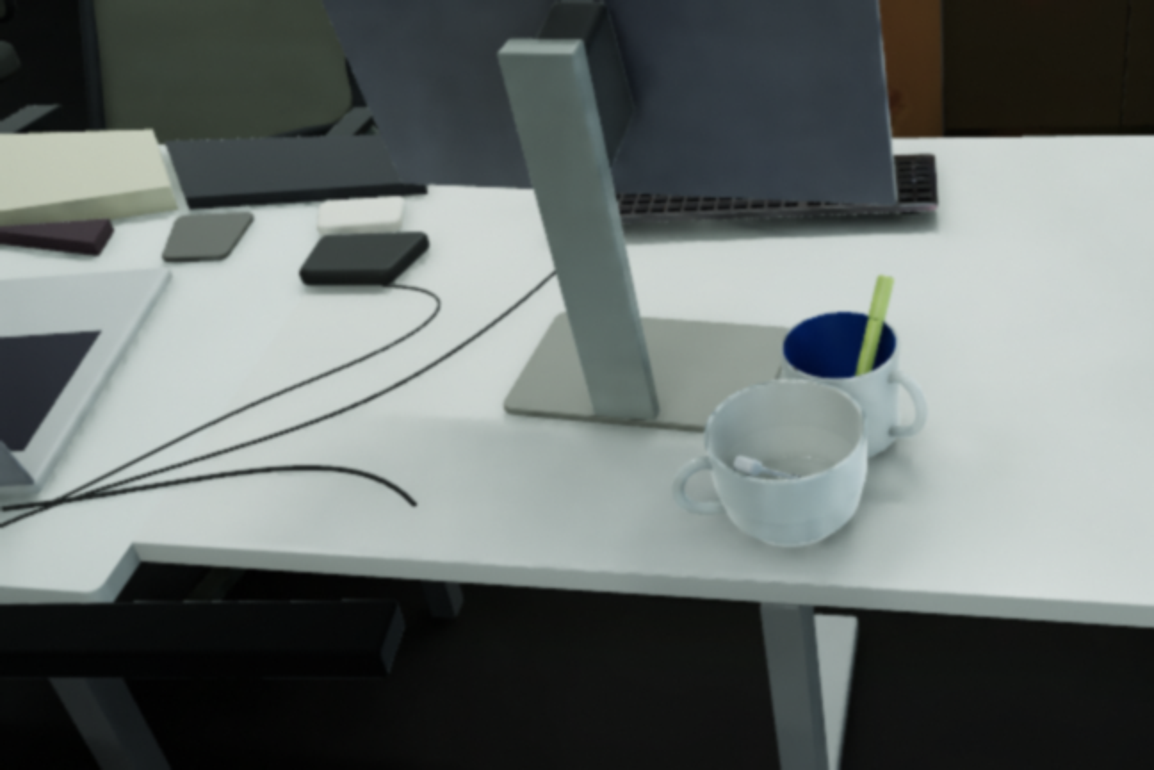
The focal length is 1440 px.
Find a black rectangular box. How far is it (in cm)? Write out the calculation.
Location: (362, 259)
Edges: (308, 258), (420, 258)
Size in pixels = 420 - 308 = 112 px
Physical size: about 12.9 cm
Depth = focal length * physical size / size in pixels = 1440 * 12.9 / 112 = 165.9 cm
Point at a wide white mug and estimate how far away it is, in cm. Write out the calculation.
Location: (741, 425)
Edges: (705, 428), (861, 487)
Size in pixels = sqrt((861 - 705)^2 + (487 - 428)^2) = 167 px
Physical size: about 13.8 cm
Depth = focal length * physical size / size in pixels = 1440 * 13.8 / 167 = 119.0 cm
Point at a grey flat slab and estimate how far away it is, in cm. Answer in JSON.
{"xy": [182, 243], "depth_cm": 174.4}
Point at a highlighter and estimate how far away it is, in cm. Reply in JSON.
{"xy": [866, 357], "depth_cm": 128.0}
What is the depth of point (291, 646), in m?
1.19
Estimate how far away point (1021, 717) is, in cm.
207.6
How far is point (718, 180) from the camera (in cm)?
130.2
